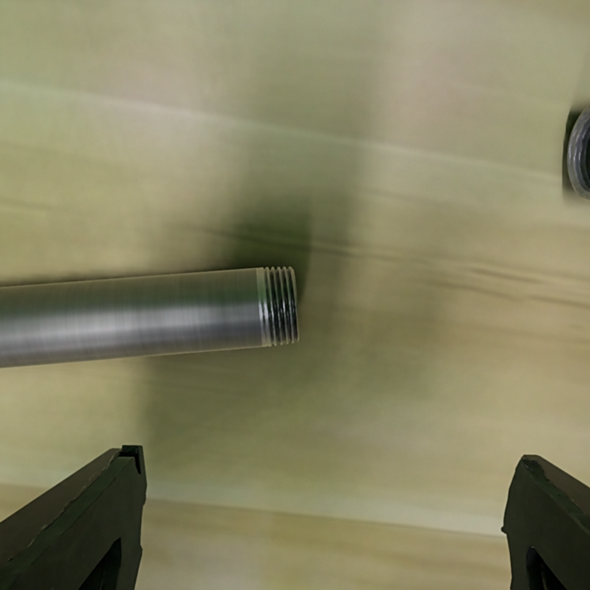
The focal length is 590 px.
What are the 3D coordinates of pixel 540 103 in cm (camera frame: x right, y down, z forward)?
(10.2, -8.0, 24.4)

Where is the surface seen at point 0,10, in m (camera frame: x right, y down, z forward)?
(-0.111, -0.108, 0.222)

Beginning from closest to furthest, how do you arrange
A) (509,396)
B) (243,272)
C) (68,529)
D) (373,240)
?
(68,529), (243,272), (373,240), (509,396)

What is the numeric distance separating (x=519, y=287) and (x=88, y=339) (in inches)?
7.22

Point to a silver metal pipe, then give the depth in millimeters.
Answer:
(121, 322), 219 millimeters

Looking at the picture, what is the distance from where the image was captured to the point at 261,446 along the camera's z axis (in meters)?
0.27

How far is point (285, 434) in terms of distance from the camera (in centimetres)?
26.9

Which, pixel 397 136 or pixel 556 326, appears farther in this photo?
pixel 556 326

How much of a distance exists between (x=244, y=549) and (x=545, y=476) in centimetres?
22.8

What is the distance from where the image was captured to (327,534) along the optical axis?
0.28 metres

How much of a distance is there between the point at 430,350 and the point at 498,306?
3.6cm

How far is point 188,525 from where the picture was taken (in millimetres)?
276

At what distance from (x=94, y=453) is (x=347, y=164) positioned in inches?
6.67

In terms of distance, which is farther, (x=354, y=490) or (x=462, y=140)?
(x=354, y=490)

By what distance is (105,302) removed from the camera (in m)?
0.22

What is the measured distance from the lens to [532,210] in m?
0.25

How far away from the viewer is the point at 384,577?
0.29 metres

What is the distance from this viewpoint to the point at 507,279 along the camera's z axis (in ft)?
0.85
